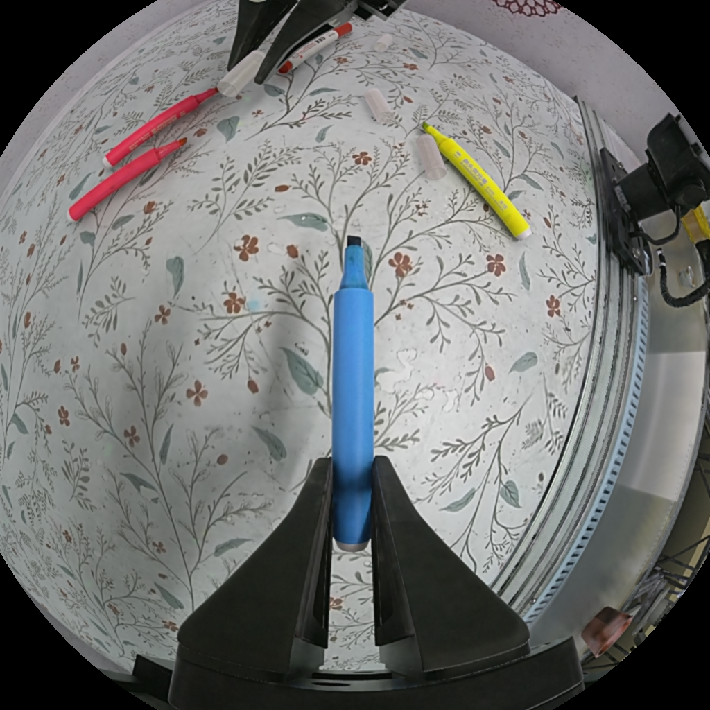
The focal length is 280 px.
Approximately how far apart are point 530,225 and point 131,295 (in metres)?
0.31

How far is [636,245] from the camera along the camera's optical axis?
19.0 cm

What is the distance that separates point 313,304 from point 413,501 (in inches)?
5.42

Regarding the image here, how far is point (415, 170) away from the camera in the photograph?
0.17 m

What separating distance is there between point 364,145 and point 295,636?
0.807 feet

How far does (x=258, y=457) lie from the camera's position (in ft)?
0.49

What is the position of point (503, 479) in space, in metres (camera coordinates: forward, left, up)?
(0.170, -0.108, -0.090)

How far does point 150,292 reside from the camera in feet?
0.47

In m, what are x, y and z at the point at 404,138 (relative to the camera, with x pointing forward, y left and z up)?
(0.174, -0.039, 0.172)

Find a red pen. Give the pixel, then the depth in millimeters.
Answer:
[190, 104], 141 millimeters

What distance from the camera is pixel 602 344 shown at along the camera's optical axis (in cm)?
19.5

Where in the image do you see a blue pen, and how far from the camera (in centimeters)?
(356, 346), 9.4 centimeters

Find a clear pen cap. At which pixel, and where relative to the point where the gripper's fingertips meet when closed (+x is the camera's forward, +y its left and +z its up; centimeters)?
(435,170), offset (7.3, -6.1, 18.1)

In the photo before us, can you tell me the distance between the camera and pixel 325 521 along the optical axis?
2.62 inches

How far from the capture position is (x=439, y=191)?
0.17m

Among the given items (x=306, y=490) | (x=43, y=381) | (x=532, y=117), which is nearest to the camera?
(x=306, y=490)

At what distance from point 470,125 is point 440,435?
271mm

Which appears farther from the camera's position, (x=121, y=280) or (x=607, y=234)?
(x=607, y=234)

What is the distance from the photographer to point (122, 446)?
13.7cm

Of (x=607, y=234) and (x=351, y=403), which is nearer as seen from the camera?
(x=351, y=403)

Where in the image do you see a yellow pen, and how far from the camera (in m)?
[490,188], 0.165 m
